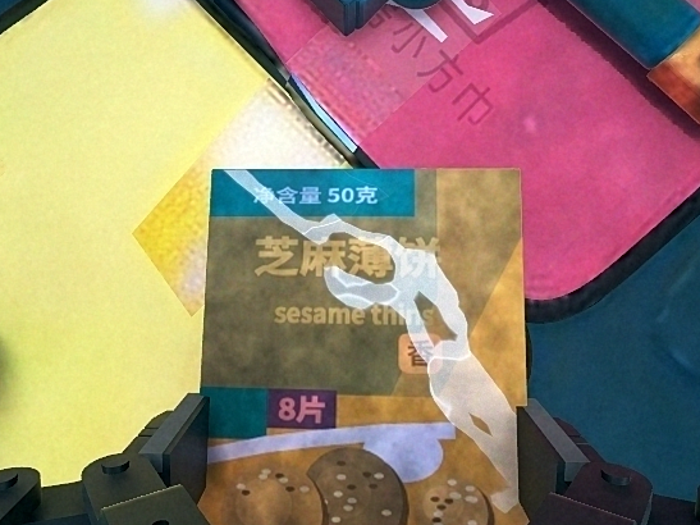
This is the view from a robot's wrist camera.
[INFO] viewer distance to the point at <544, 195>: 241 mm.
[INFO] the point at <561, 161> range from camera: 242 mm.
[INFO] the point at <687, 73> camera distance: 220 mm.
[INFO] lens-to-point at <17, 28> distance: 246 mm.
